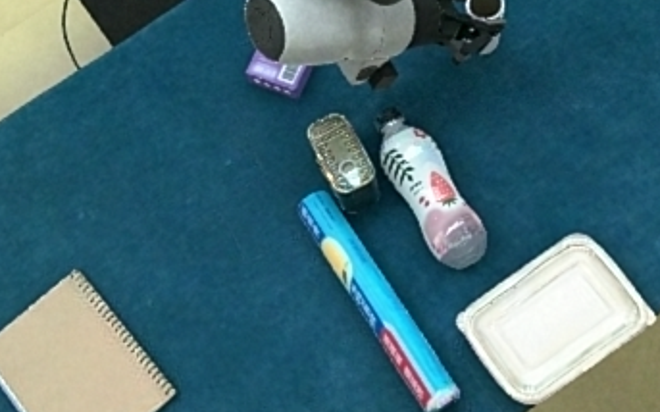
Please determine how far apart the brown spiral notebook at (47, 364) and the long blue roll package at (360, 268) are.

40.2 centimetres.

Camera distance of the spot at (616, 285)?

116.3 centimetres.

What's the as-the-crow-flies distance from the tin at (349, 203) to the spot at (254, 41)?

27.4 centimetres.

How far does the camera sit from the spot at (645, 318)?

114.5 centimetres.

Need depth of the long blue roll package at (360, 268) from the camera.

120.3 centimetres.

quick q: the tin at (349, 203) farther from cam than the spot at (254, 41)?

Yes.

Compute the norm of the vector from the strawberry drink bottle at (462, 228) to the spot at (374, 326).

15.4 centimetres.

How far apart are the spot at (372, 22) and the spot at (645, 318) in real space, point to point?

45.6 centimetres.

